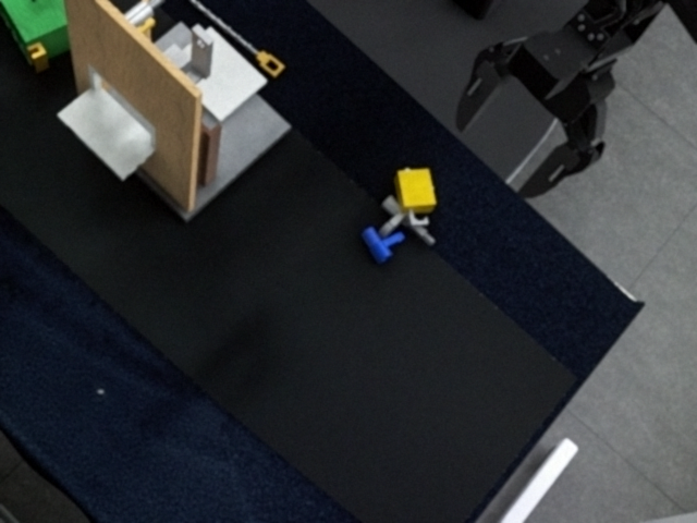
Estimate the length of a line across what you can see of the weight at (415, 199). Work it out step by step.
Real span ~ 6.6 cm
Opposite edges: (410, 170), (421, 225)
Span in the image = sqrt((421 - 410)**2 + (225 - 170)**2) = 56 px
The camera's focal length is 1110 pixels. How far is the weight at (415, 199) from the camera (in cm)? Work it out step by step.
Distance from the camera = focal length * real span / span in the image = 1110 * 6.6 / 56 = 130.8 cm
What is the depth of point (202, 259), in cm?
122.5
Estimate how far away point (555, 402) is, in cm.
124.1
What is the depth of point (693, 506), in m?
1.984
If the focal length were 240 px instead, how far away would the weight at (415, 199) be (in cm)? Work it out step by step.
Distance from the camera = focal length * real span / span in the image = 240 * 6.6 / 56 = 28.3 cm
